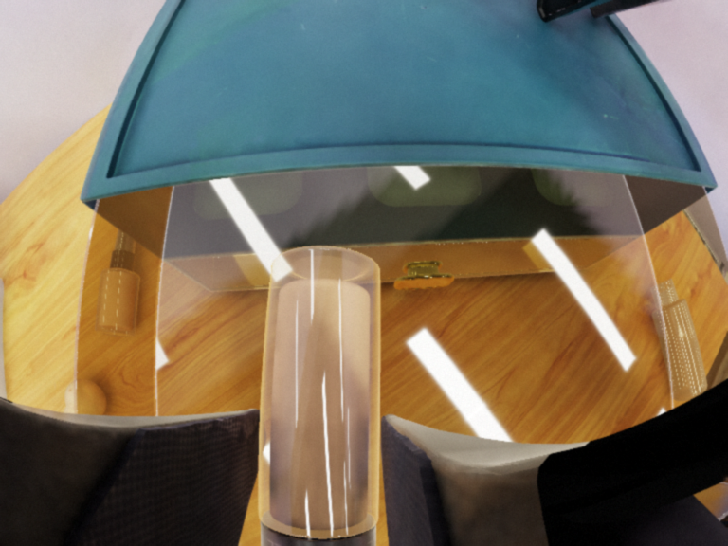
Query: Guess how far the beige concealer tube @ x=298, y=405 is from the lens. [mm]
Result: approximately 74 mm
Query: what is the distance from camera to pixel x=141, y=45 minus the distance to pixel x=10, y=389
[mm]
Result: approximately -90 mm
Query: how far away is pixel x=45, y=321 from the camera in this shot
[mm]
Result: approximately 259 mm
